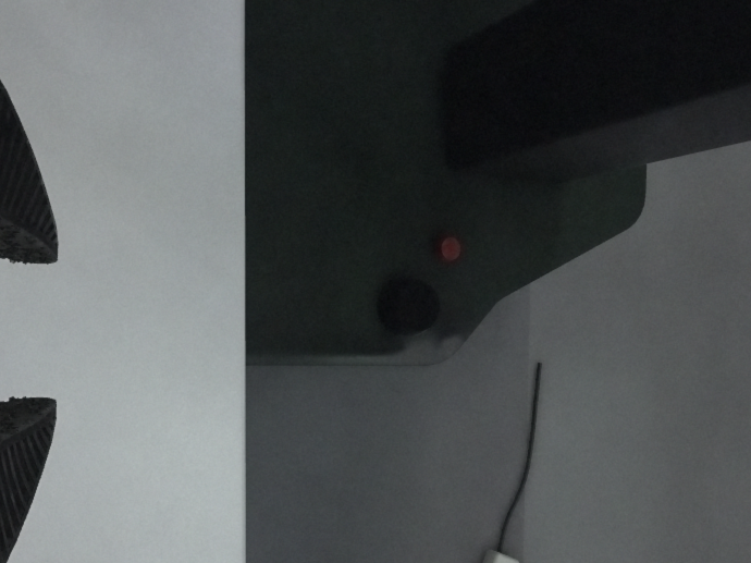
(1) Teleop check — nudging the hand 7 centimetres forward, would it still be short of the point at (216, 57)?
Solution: yes
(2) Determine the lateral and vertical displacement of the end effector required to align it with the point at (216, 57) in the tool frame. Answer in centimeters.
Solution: right: 0.4 centimetres; up: 12.1 centimetres
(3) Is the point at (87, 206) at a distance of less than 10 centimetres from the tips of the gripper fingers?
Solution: no
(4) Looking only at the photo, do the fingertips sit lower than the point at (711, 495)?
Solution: no
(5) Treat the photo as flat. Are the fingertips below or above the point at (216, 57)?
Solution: below
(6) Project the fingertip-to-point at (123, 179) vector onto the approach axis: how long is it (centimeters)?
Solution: approximately 14.8 centimetres
